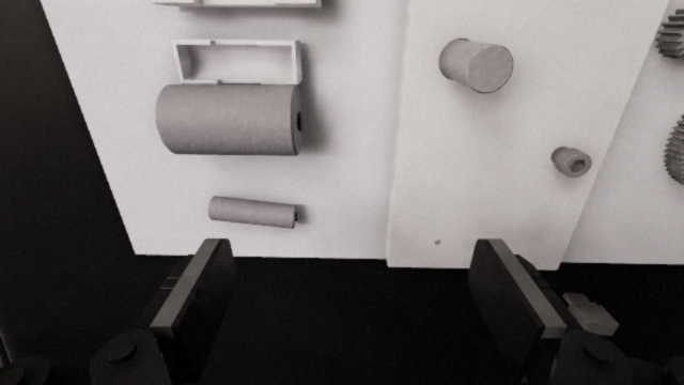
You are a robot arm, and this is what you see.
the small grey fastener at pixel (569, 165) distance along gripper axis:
4.2 cm.
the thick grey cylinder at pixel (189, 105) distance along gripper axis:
4.5 cm.
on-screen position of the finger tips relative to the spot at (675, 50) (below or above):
Below.
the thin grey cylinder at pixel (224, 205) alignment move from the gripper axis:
Left by 7.0 cm / down by 1.8 cm.
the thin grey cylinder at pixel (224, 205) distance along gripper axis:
6.2 cm.
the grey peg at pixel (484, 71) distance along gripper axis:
2.2 cm.
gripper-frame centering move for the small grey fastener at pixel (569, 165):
Right by 10.1 cm / up by 1.5 cm.
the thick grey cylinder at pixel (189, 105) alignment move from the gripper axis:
Left by 6.9 cm / up by 4.2 cm.
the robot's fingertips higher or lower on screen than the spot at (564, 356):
Higher.
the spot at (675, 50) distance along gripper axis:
6.1 cm.
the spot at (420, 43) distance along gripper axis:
5.8 cm.
